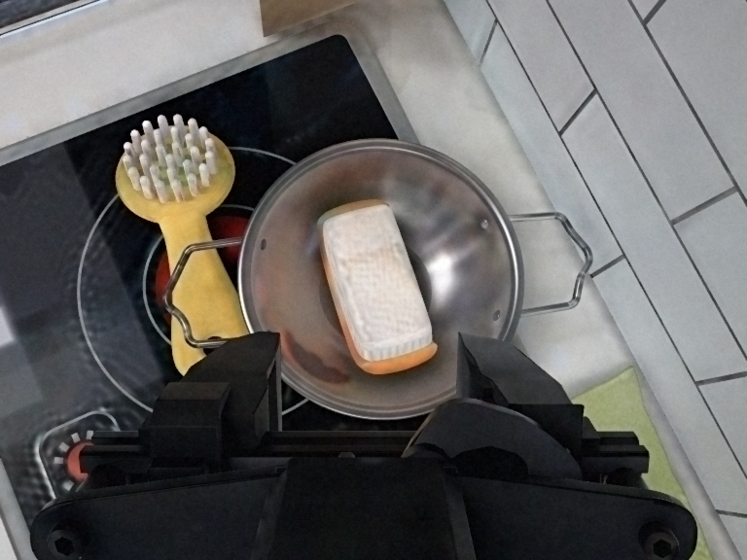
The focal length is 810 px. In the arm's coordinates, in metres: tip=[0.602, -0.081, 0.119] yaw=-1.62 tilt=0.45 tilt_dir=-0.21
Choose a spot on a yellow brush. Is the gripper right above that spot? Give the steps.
Yellow brush: pixel (195, 159)
Going straight down, the gripper lands at: (350, 402)
Offset right in the picture ≈ -0.055 m
Offset up in the picture ≈ 0.086 m
Picture right, in the arm's axes = (cos(yaw), sin(yaw)) = (cos(-1.62), sin(-1.62)) = (-0.049, -0.999)
Picture up, in the arm's axes = (-sin(yaw), cos(yaw)) = (0.999, -0.049)
Move = offset right × picture right + offset up × picture up = -0.055 × (-0.049, -0.999) + 0.086 × (0.999, -0.049) = (0.089, 0.051) m
Target = tip + move = (0.602, -0.081) + (0.089, 0.051) = (0.691, -0.030) m
Distance to move = √(0.089² + 0.051²) = 0.103 m
Lined up (within 0.02 m)? 0.103 ≥ 0.02, so no
